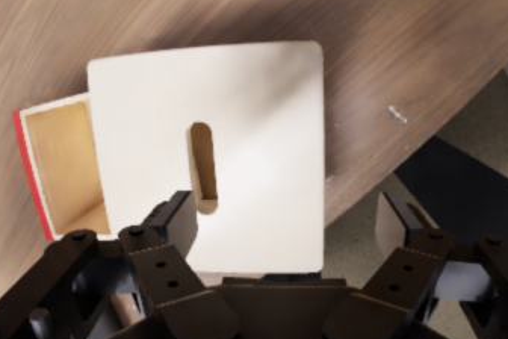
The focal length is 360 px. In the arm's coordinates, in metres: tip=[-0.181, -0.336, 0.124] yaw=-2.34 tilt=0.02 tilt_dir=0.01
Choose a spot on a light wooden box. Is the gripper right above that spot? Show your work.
Light wooden box: at (271, 188)
Going straight down, the gripper lands at: (289, 167)
Error right in the image ≈ -0.011 m
Error up in the image ≈ -0.013 m
Image right, in the arm's axes = (cos(yaw), sin(yaw)) = (cos(-2.34), sin(-2.34)) = (-0.696, -0.718)
Image up, in the arm's axes = (-sin(yaw), cos(yaw)) = (0.718, -0.696)
Move = error right · image right + error up · image up = -0.011 · (-0.696, -0.718) + (-0.013) · (0.718, -0.696) = (-0.002, 0.017) m
New position = tip + move = (-0.181, -0.336) + (-0.002, 0.017) = (-0.183, -0.319) m
Distance to move = √((-0.002)² + 0.017²) = 0.017 m
Lined up (within 0.02 m)? 0.017 < 0.02, so yes
